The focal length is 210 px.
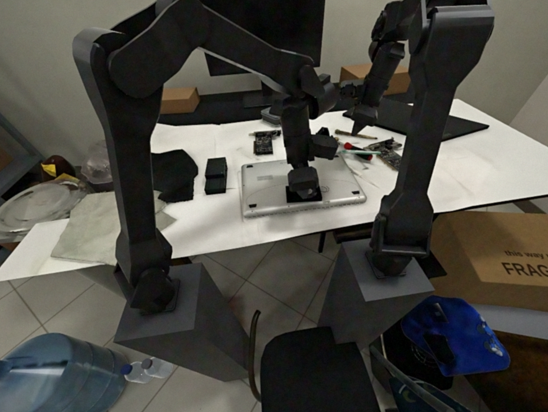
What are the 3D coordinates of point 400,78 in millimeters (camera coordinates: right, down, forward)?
(608, -584, 1058)

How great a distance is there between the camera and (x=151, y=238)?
317 mm

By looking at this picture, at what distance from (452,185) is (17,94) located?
195.1cm

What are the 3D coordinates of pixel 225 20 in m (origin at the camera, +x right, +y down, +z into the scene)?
(-0.052, -0.201, 0.264)

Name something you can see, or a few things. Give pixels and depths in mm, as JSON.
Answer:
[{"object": "blue bag", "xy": [429, 332], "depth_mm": 646}, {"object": "large black heatsink", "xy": [216, 165], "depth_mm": 673}, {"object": "black graphics card", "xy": [391, 157], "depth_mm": 696}, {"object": "black cloth", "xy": [175, 183], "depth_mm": 668}, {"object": "blue water jug", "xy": [74, 387], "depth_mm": 716}]

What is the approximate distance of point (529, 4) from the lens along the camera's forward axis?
45.32 inches

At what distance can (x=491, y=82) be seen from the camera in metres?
1.387

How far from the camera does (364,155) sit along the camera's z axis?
0.689m

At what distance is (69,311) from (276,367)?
1.346 metres

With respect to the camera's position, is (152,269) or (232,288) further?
(232,288)

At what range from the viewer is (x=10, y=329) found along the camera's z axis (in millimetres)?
1159

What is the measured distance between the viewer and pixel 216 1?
0.892 m

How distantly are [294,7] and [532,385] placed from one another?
154.7cm

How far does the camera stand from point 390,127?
83.2cm

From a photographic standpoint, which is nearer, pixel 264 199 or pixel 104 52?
pixel 104 52

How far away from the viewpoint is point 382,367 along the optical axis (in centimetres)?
76.4

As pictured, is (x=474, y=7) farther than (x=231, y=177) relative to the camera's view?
No

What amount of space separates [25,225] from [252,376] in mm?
929
